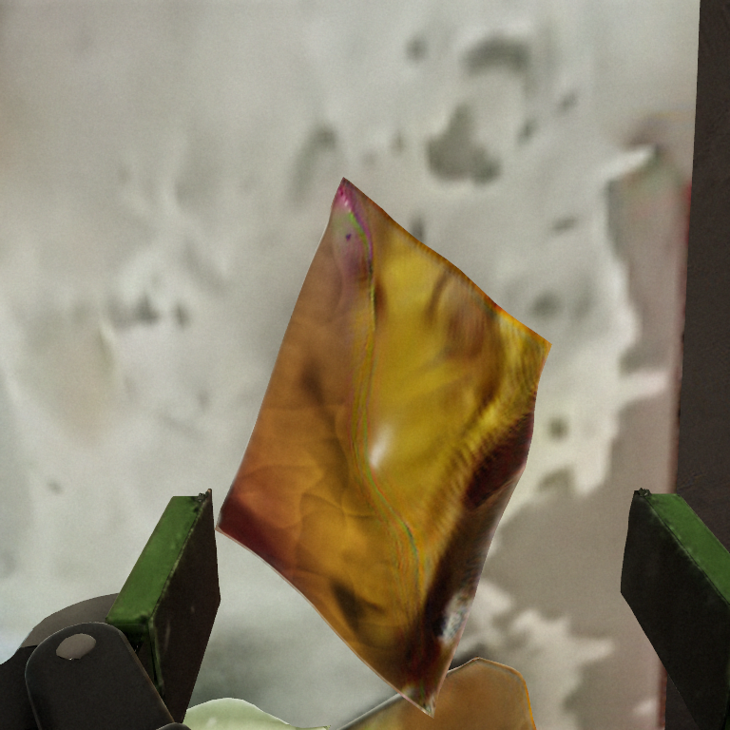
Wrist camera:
The 3D distance between the spot at 342,271 and the gold packet seen at 399,492 comes to 52 millimeters.
The real-world distance between the spot at 702,640 and the spot at 239,543 is approximately 116 millimeters.
Straight-line distance, the spot at 481,718 to the spot at 377,269: 168 millimeters.
Comparing how far the spot at 377,269 and the spot at 239,543 are from the camera, the farther is the spot at 239,543.
Ranking the gold packet seen at 399,492 and the spot at 702,640 by depth, the farther comes out as the gold packet seen at 399,492.
From the camera's viewpoint, the farther of the spot at 394,287 and the spot at 481,718 is the spot at 481,718.
